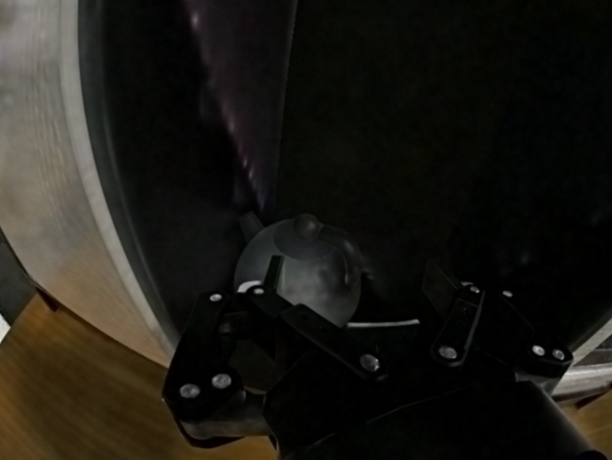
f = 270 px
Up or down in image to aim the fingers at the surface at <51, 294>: down
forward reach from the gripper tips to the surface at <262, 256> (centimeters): 5.1
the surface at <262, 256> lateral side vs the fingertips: left
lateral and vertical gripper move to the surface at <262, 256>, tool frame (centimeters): left: 6.6; down: 1.7
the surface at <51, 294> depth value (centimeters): 21.2
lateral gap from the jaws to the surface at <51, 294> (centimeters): left: 34.2
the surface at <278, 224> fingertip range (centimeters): 10.2
